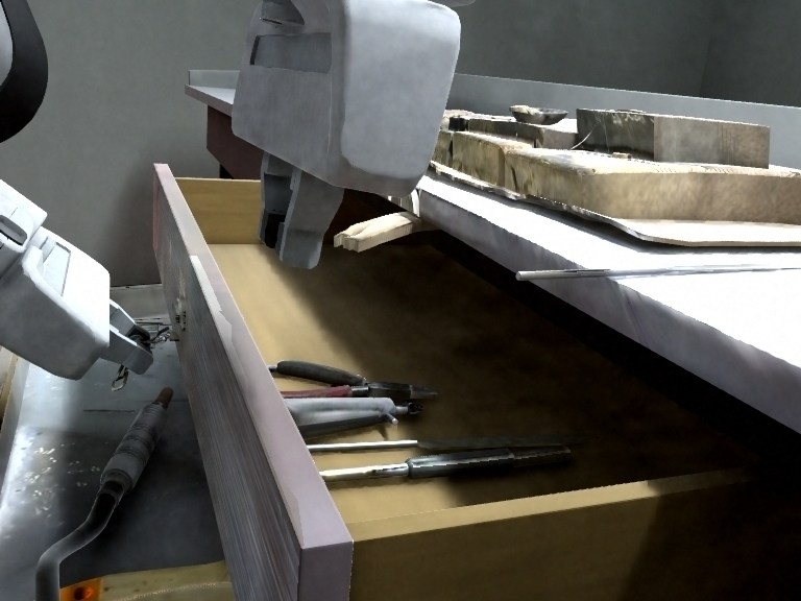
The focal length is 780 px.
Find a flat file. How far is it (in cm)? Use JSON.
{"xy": [475, 443], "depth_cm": 53.0}
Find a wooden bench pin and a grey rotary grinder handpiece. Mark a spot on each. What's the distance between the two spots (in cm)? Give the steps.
Wooden bench pin: at (378, 229), depth ≈ 61.5 cm
Grey rotary grinder handpiece: at (129, 449), depth ≈ 60.9 cm
Offset across the image ≈ 25.8 cm
Depth offset = 61.5 − 60.9 = 0.6 cm
Straight-line distance = √(offset across the image² + depth offset²) = √(25.8² + 0.6²) = 25.8 cm
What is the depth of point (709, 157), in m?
0.591
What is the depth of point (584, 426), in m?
0.583
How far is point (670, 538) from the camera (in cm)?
33.4
